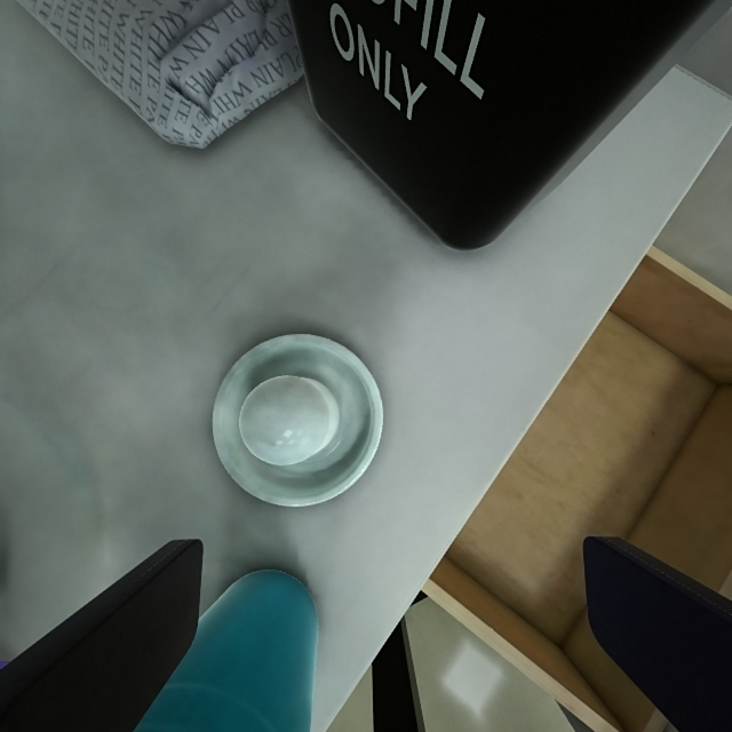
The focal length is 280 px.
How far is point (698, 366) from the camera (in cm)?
35.0
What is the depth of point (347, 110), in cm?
16.4
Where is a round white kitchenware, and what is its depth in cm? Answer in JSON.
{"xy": [265, 437], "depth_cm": 12.1}
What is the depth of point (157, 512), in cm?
17.9
